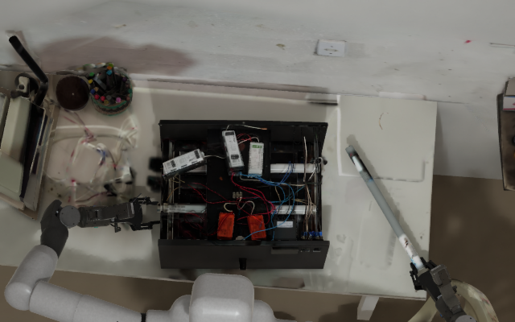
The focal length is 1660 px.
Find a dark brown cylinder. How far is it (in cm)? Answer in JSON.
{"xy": [76, 92], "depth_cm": 469.5}
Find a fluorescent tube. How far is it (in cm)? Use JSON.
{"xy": [378, 198], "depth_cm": 461.8}
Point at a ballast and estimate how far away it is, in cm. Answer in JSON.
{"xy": [235, 161], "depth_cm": 444.5}
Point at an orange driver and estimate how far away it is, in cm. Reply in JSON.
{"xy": [224, 227], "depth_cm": 440.4}
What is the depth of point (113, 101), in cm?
465.2
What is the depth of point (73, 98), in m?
4.694
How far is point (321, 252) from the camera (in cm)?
445.2
